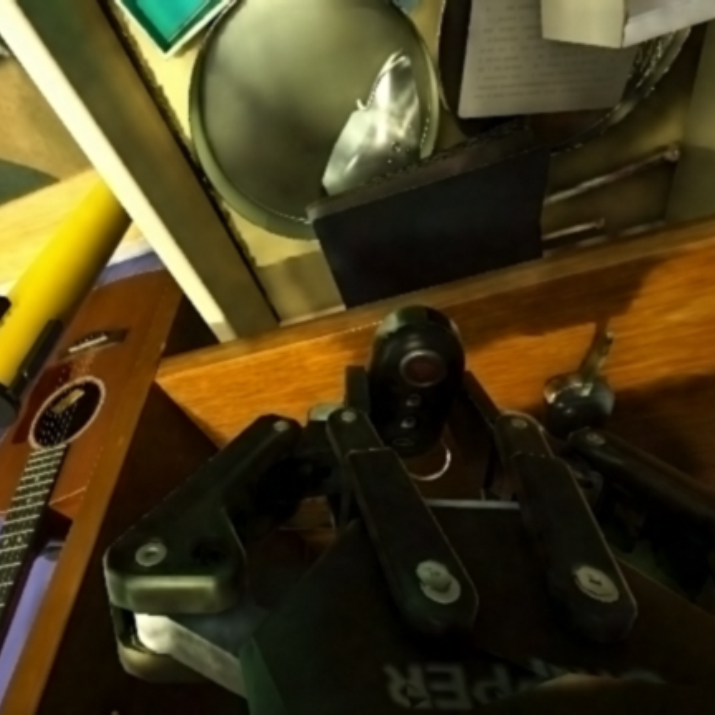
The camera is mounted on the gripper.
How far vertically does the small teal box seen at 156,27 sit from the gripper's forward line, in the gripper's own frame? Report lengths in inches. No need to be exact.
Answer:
In the eye-in-hand camera, the up/down gap between the gripper's aim and the small teal box seen at 156,27 is 6 in up.
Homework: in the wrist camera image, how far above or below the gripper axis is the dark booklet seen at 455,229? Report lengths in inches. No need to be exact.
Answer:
The up/down offset of the dark booklet seen at 455,229 from the tool axis, in the gripper frame, is 2 in up.
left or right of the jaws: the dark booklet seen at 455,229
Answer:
The dark booklet seen at 455,229 is positioned to the gripper's right.
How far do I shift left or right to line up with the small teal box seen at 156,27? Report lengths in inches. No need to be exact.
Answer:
The side-to-side move that centers the gripper on the small teal box seen at 156,27 is 5 in to the left.
